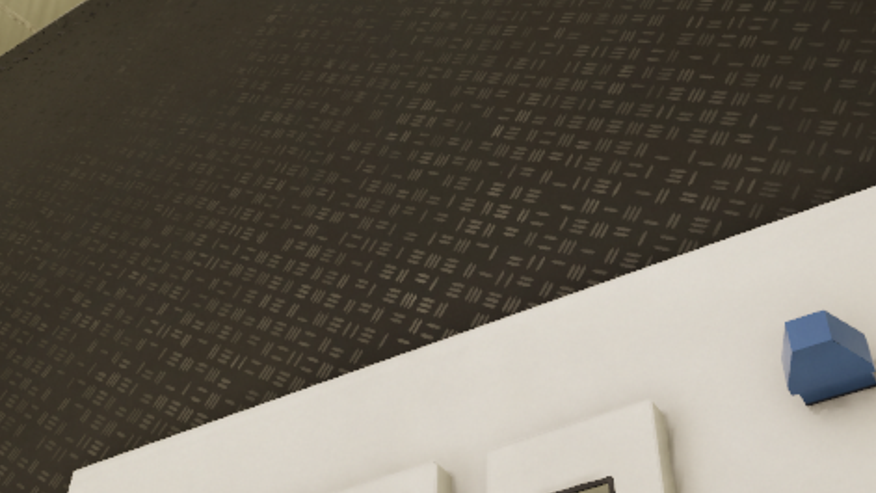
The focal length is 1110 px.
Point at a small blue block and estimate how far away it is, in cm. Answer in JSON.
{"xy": [822, 343], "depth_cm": 25.6}
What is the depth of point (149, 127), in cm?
54.6
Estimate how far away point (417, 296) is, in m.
0.38
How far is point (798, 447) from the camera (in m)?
0.27
